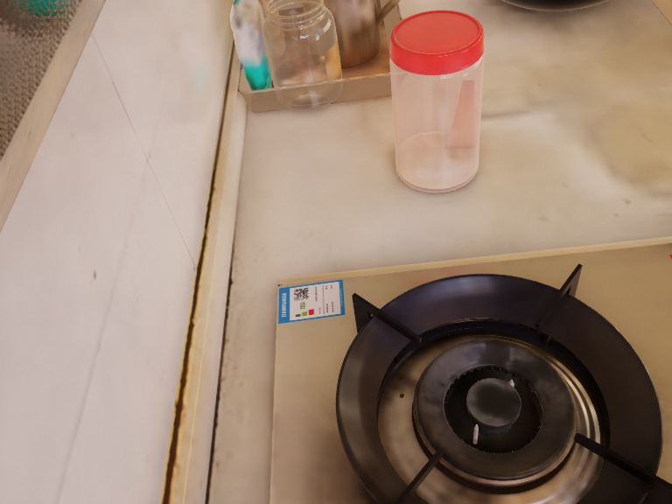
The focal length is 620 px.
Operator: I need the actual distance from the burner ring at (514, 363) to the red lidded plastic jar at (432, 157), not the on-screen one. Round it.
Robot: 26cm
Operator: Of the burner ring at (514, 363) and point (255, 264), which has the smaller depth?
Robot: the burner ring at (514, 363)
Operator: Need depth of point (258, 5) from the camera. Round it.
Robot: 86cm
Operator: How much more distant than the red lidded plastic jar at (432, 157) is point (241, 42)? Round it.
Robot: 16cm
